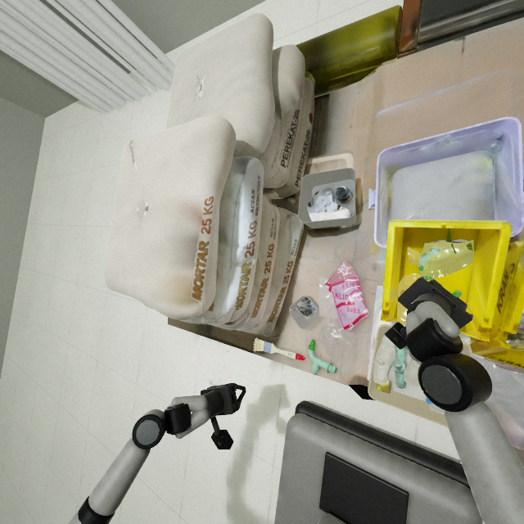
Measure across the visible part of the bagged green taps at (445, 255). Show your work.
Actual size ≈ 7.5 cm
Opposite edges: (438, 240), (454, 272)
Apparent size = √((454 - 438)² + (272 - 240)²) = 36 px
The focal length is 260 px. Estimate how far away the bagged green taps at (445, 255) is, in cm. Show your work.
Distance = focal length × actual size / apparent size = 260 × 7.5 / 36 = 54.2 cm
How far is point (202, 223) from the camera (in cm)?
53.7
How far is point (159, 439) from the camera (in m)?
0.544
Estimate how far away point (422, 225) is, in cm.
46.5
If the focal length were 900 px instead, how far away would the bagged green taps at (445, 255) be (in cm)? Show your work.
Distance = focal length × actual size / apparent size = 900 × 7.5 / 36 = 187.5 cm
